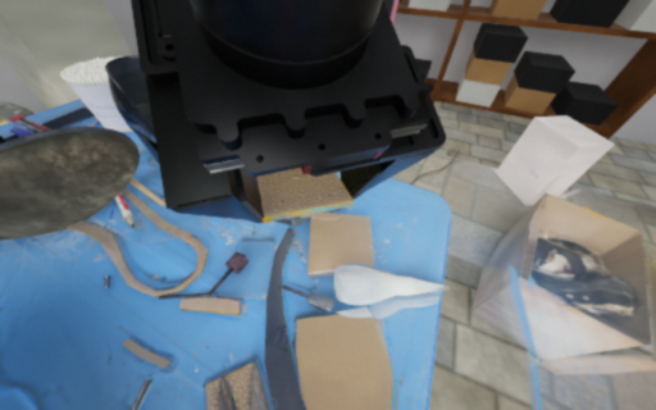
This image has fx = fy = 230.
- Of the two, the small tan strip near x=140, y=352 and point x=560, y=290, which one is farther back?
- point x=560, y=290
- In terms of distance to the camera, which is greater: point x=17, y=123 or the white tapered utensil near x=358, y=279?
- point x=17, y=123
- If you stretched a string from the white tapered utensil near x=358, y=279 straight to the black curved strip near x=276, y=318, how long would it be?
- 7.1 centimeters
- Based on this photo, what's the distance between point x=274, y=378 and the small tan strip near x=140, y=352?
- 9.8 centimeters
